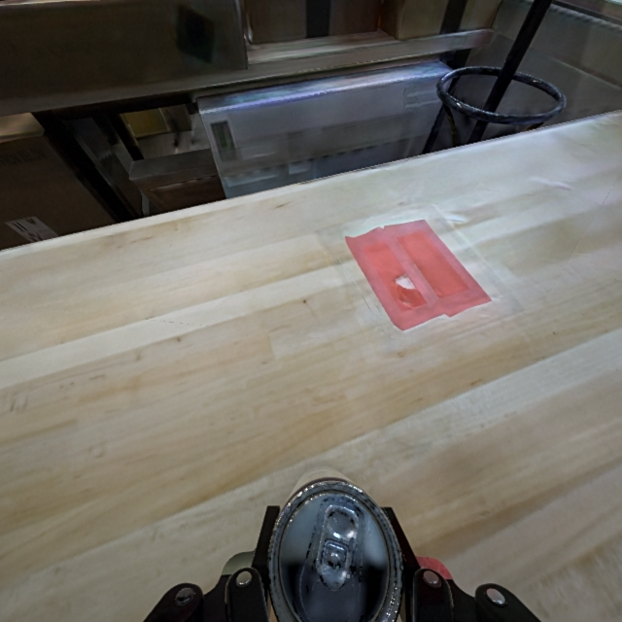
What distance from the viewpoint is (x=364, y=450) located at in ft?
0.760

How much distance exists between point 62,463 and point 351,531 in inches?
10.93

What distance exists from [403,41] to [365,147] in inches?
11.54

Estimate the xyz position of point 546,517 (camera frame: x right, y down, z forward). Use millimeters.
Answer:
(196, 171, 207)

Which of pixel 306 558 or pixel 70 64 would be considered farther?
pixel 70 64

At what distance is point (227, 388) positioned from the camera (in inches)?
10.22

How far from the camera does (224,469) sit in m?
0.224

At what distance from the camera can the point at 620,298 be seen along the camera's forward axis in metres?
0.312

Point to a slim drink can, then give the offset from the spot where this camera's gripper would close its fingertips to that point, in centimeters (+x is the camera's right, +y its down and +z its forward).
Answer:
(340, 544), offset (0.3, -2.1, -3.6)

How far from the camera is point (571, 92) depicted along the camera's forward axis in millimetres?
717

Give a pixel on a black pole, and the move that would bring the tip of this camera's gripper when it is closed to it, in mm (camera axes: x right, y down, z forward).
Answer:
[495,93], offset (487, -698, 539)

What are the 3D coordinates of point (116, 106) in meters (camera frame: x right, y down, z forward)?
(-0.559, -0.586, 0.716)

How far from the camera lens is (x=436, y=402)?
0.827ft

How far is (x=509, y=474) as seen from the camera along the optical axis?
22.2cm

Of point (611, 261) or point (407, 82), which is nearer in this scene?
point (611, 261)

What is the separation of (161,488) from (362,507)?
202 millimetres

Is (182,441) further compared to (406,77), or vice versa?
(406,77)

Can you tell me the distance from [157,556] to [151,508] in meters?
0.033

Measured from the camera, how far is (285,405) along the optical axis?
0.823 ft

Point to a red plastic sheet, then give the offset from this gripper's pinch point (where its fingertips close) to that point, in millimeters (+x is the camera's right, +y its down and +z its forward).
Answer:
(450, 291), offset (167, -138, 181)
